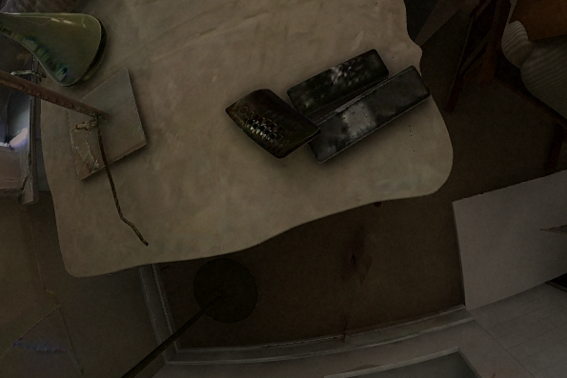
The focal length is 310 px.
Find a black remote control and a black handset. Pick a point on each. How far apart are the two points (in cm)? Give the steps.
Black remote control: pixel (308, 102), depth ≈ 39.6 cm
Black handset: pixel (268, 109), depth ≈ 37.9 cm
Difference in the image plane ≈ 5.2 cm
Depth difference = 39.6 - 37.9 = 1.7 cm
Straight-line distance = √(difference in the image plane² + depth difference²) = √(5.2² + 1.7²) = 5.5 cm
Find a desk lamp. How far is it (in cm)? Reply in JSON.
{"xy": [70, 48], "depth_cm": 40.3}
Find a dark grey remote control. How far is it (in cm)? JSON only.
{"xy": [345, 126], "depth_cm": 38.2}
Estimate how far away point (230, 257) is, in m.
1.031
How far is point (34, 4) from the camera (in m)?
0.392
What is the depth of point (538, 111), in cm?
87.2
